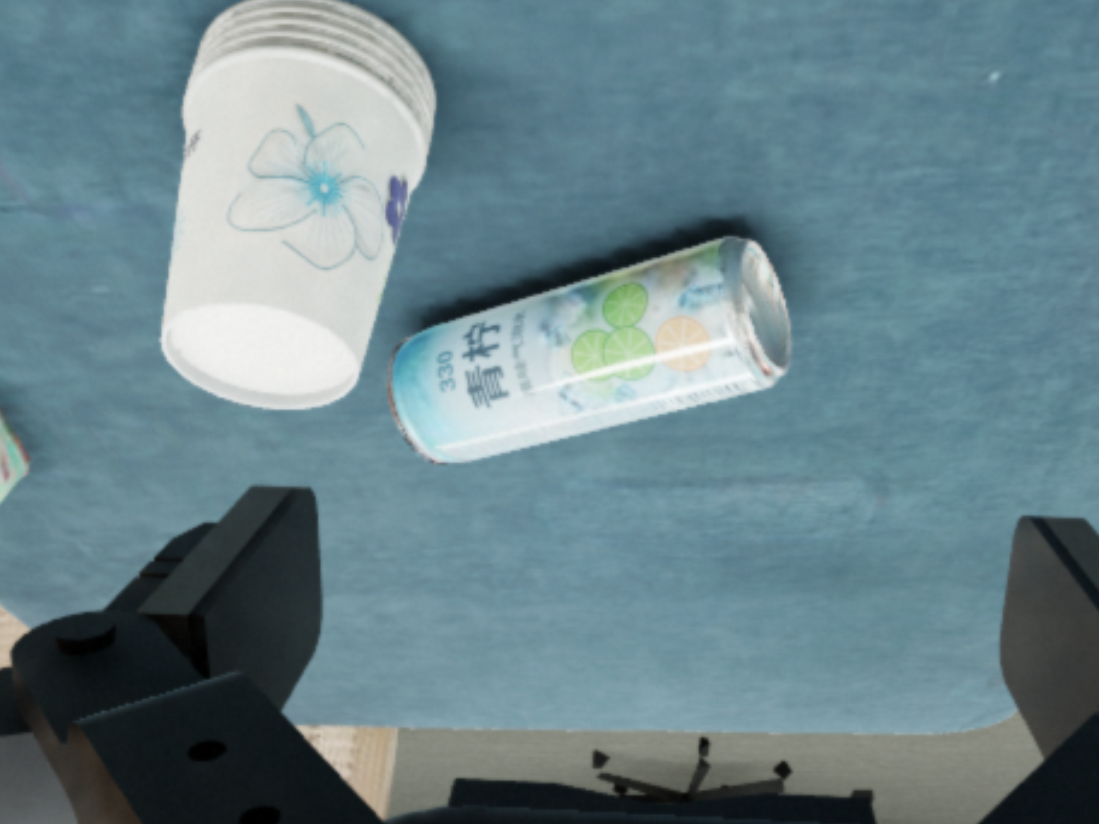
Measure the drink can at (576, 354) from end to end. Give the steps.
Physical size ≈ 15.5 cm
Endpoints: (388, 402), (785, 302)
Size in pixels = √((785 − 388)² + (402 − 302)²) = 409 px
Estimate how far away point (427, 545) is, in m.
0.678
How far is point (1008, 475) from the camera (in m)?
0.588
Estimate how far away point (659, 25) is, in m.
0.353
